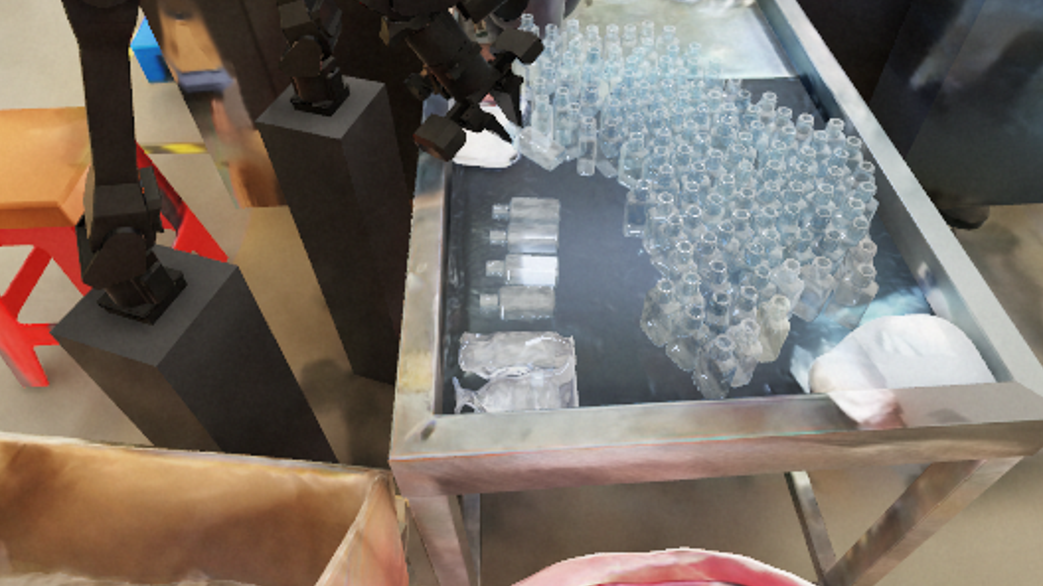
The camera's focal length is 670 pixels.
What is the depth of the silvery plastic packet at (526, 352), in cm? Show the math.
True span ~ 11.6 cm
Edge pixels: (458, 357), (574, 350)
Span in the image = sqrt((574 - 458)**2 + (357 - 350)**2) = 116 px
Depth = focal length * true span / span in the image = 670 * 11.6 / 116 = 67.0 cm
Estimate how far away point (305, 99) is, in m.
0.976
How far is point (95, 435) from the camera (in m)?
1.390
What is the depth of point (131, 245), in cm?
65.7
